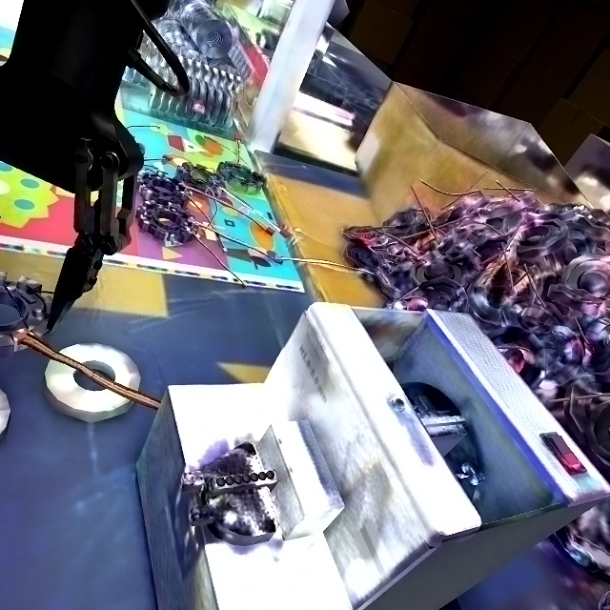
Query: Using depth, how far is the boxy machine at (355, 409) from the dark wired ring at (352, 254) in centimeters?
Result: roughly 38.6 centimeters
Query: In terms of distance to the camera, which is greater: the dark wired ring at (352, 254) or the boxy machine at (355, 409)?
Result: The dark wired ring is deeper.
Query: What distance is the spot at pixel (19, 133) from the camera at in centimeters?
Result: It's about 24.6 centimeters away.
